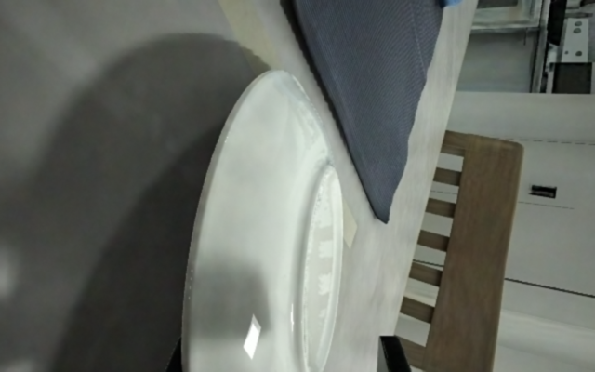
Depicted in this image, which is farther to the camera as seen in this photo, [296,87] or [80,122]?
[296,87]

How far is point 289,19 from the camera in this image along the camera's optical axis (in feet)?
0.82

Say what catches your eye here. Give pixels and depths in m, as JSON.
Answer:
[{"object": "dark blue table mat", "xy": [343, 35], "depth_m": 0.313}, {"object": "chair", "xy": [469, 310], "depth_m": 0.673}, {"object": "white plate", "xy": [264, 161], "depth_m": 0.158}]

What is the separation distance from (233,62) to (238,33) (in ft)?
0.05

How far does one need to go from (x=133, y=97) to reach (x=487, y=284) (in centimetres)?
67.4

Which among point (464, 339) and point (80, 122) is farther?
point (464, 339)

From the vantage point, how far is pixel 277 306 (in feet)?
0.51

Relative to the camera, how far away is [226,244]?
0.457ft

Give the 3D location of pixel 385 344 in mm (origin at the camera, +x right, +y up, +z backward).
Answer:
(29, -53, -144)

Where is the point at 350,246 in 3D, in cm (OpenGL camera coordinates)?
(4.9, -5.5, -39.4)

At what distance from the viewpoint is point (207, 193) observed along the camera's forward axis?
0.14 m

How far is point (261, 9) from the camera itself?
0.736 ft

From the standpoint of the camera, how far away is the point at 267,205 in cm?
15.4

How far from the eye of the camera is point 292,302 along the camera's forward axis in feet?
0.55

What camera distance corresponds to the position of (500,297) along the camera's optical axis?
682 millimetres

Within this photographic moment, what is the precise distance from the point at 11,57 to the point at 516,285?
1.93 meters

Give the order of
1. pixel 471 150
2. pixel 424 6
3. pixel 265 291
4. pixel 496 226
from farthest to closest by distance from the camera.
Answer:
pixel 471 150 → pixel 496 226 → pixel 424 6 → pixel 265 291

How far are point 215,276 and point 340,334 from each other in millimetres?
291
